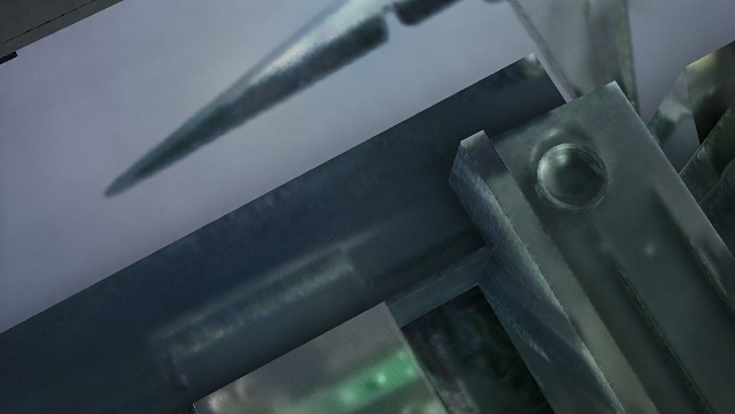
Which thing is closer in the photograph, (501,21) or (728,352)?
(728,352)

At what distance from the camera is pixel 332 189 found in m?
0.357

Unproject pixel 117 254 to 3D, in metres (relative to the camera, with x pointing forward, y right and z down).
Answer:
(0.390, -0.071, 0.014)

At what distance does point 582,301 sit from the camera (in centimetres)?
32.1

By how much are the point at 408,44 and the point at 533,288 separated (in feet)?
0.393

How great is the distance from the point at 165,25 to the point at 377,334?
0.141m

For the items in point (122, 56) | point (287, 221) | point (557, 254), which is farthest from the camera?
point (122, 56)

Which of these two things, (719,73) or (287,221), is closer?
(287,221)

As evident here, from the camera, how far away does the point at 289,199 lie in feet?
1.166

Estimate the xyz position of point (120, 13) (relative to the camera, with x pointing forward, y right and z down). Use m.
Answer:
(0.418, -0.076, -0.059)

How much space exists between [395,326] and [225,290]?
0.154 ft

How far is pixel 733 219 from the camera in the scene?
366mm

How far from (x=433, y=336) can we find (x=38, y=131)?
0.130 m

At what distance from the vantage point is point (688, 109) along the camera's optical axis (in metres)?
0.385

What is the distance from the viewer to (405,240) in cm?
35.3

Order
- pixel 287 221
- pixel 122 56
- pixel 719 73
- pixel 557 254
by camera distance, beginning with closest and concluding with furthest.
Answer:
pixel 557 254 < pixel 287 221 < pixel 719 73 < pixel 122 56

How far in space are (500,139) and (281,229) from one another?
2.39 inches

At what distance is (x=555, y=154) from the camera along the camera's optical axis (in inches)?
13.52

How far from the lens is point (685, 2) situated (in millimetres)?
446

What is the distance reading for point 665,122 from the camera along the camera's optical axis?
40.2cm

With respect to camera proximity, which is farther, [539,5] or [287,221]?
[539,5]

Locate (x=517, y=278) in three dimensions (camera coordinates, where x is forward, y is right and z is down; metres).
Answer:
(0.343, 0.038, 0.018)

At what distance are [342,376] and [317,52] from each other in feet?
0.434
